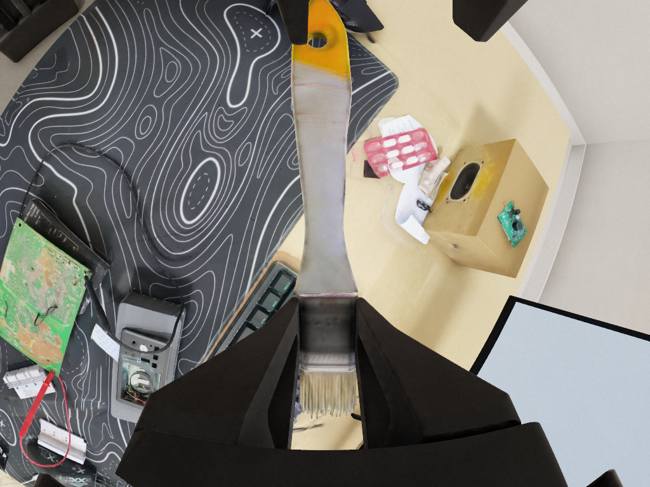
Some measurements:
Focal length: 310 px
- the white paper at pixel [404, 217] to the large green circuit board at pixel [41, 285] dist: 0.447 m
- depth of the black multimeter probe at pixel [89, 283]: 0.228 m
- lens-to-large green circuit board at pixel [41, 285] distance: 0.227 m
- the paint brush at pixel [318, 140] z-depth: 0.106 m
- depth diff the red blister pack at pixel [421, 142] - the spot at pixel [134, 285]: 0.104 m
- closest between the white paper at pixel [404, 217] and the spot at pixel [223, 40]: the spot at pixel [223, 40]
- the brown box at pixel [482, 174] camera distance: 0.365 m
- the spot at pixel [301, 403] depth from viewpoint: 0.120 m
